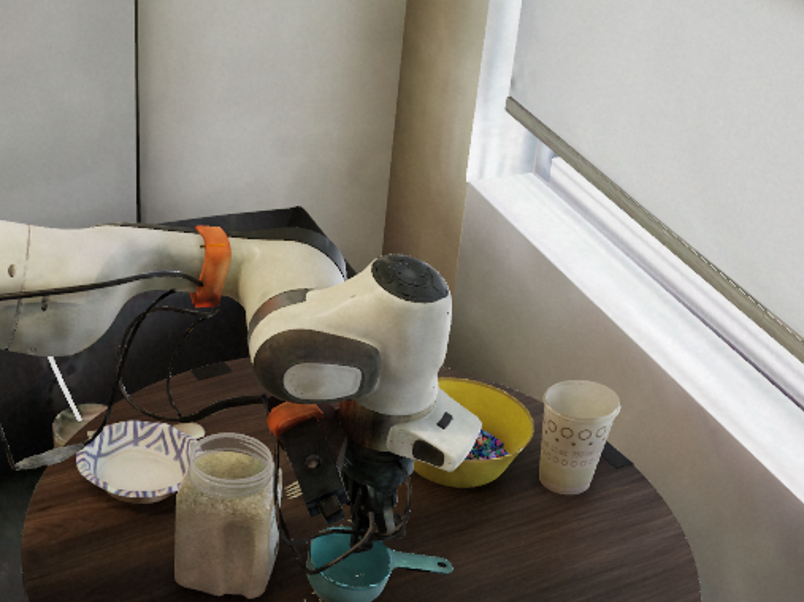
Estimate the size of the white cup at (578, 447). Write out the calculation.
True size ≈ 13.7 cm
Edge pixels: (576, 494), (582, 380)
Size in the image = √((582 − 576)² + (494 − 380)²) = 114 px
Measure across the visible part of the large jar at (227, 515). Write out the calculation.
True size ≈ 17.4 cm
Edge pixels: (224, 593), (231, 432)
Size in the image = √((231 − 224)² + (593 − 432)²) = 161 px
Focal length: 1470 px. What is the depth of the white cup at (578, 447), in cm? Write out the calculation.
Distance from the camera = focal length × true size / size in the image = 1470 × 13.7 / 114 = 176.7 cm
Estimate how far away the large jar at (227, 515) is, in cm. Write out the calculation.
Distance from the camera = focal length × true size / size in the image = 1470 × 17.4 / 161 = 158.9 cm
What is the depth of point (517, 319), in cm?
280.1
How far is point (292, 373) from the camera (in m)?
1.279
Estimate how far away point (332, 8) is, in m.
3.007
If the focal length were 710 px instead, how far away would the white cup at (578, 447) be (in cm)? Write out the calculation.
Distance from the camera = focal length × true size / size in the image = 710 × 13.7 / 114 = 85.3 cm
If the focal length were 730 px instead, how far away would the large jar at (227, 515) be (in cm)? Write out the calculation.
Distance from the camera = focal length × true size / size in the image = 730 × 17.4 / 161 = 78.9 cm
